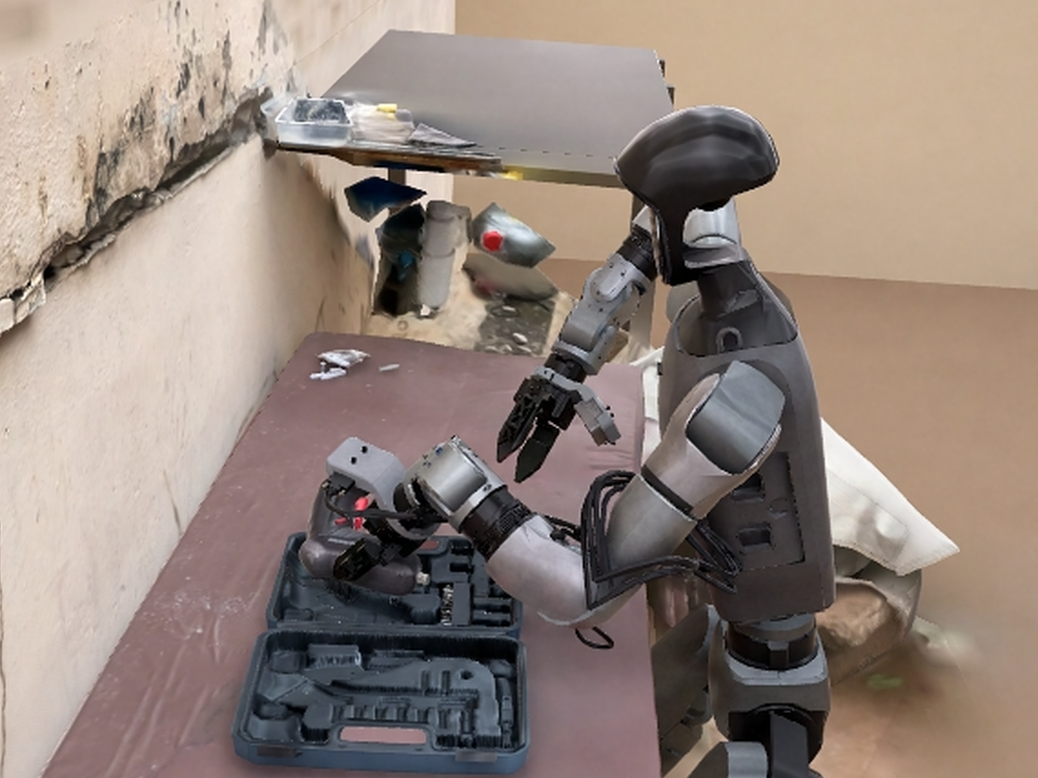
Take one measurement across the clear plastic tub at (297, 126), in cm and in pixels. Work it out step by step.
Physical size ≈ 11.4 cm
Opposite edges: (275, 123), (352, 123)
Size in the image = 352 − 275 = 77 px
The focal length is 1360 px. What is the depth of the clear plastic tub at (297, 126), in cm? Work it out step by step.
Depth = focal length × physical size ÷ size in the image = 1360 × 11.4 ÷ 77 = 201.4 cm
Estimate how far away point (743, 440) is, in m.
1.098
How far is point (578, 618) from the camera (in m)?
1.131
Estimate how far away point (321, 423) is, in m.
1.807
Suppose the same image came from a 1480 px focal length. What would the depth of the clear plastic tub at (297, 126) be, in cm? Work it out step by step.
Depth = focal length × physical size ÷ size in the image = 1480 × 11.4 ÷ 77 = 219.1 cm
